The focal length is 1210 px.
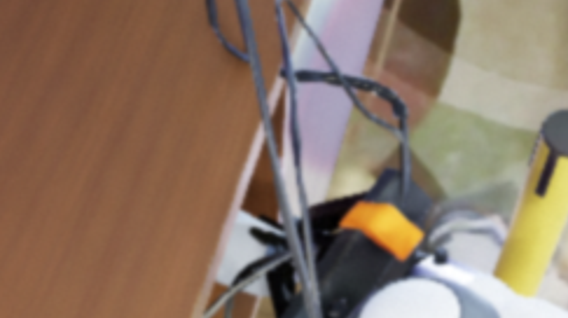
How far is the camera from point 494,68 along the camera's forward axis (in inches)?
110.96

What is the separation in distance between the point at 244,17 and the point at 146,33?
21.1 centimetres

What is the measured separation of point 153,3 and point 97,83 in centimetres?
7.9

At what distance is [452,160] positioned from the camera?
2649 millimetres

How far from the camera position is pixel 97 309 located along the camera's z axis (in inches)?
27.53

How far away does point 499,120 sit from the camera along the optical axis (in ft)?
8.94

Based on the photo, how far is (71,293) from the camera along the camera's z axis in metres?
0.70

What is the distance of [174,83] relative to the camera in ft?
2.64

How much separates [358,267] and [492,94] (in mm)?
2004

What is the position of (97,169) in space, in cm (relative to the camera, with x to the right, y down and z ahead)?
(-11.5, 0.7, 76.0)

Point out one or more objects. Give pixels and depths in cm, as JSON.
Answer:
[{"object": "barrier post", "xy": [522, 256], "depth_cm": 158.2}]

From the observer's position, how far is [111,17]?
2.748 feet

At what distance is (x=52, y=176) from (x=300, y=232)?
268 millimetres

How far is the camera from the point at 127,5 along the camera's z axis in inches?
33.26

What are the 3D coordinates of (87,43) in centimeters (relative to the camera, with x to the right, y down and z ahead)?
(-12.9, -7.6, 82.2)
